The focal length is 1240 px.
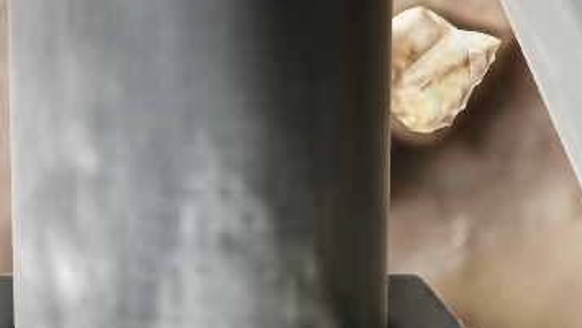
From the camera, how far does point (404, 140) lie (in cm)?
40.2

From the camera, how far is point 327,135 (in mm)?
77

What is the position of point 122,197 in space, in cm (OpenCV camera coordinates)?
(-1.0, 0.2, 7.5)

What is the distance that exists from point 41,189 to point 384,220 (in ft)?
0.076

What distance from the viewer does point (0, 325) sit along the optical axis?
0.293 feet

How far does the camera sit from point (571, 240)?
0.424m

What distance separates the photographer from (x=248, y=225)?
0.247 feet

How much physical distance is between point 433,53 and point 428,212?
0.176ft

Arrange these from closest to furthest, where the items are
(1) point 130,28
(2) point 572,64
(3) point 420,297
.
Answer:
(1) point 130,28 < (3) point 420,297 < (2) point 572,64

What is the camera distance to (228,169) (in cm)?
7.5

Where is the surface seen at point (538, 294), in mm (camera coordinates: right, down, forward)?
(82, 43, 422)

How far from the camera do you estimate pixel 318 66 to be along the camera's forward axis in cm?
7.6

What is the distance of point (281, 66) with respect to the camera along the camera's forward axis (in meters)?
0.075

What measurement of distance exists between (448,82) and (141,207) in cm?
32.5

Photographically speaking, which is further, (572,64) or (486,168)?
(486,168)

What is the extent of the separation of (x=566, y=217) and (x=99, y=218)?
0.363 meters

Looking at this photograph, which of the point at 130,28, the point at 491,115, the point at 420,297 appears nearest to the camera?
the point at 130,28

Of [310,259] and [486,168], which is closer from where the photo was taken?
[310,259]

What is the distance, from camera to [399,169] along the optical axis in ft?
1.322

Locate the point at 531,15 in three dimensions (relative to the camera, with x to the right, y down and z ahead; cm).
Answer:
(3.3, -2.0, 17.2)
